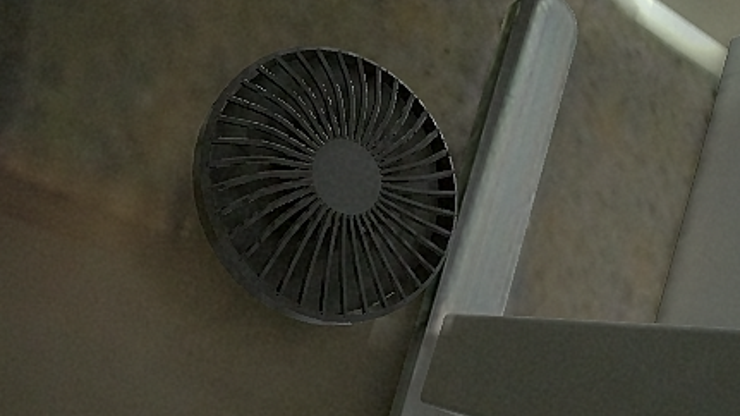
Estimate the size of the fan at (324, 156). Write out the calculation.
Real size ≈ 20.9 cm
Edge pixels: (324, 46), (324, 324)
Apparent size = 324 - 46 = 278 px
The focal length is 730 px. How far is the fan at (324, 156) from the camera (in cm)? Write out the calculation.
Depth = focal length · real size / apparent size = 730 · 20.9 / 278 = 54.9 cm
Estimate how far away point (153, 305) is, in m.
0.554
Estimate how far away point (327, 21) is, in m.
0.620
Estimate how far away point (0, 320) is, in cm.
51.1
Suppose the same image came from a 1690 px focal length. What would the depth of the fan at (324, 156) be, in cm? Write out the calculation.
Depth = focal length · real size / apparent size = 1690 · 20.9 / 278 = 127.1 cm
